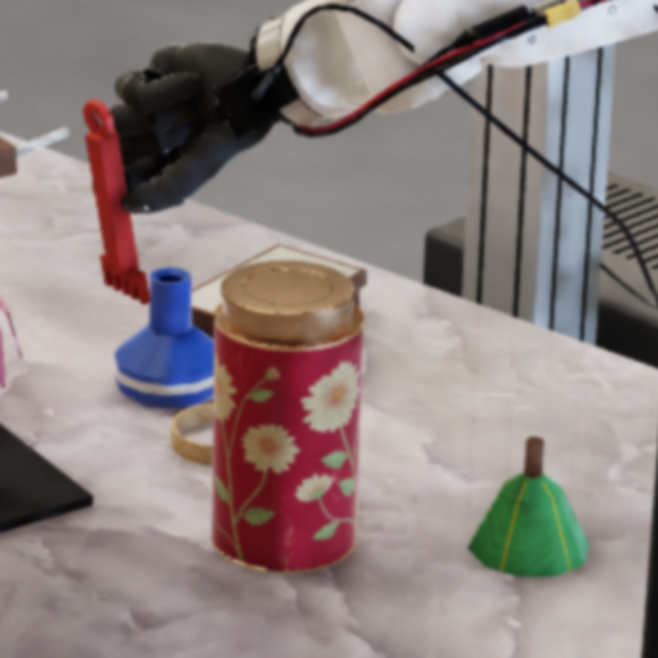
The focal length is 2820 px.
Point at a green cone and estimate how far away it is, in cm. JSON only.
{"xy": [524, 511], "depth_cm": 193.8}
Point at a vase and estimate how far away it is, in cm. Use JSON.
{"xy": [165, 346], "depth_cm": 216.2}
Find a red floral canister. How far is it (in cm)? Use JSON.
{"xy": [280, 394], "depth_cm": 188.4}
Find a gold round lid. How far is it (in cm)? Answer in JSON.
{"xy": [278, 305], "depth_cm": 187.8}
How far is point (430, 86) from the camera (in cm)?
186.4
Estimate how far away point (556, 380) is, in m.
2.23
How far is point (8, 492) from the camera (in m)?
2.02
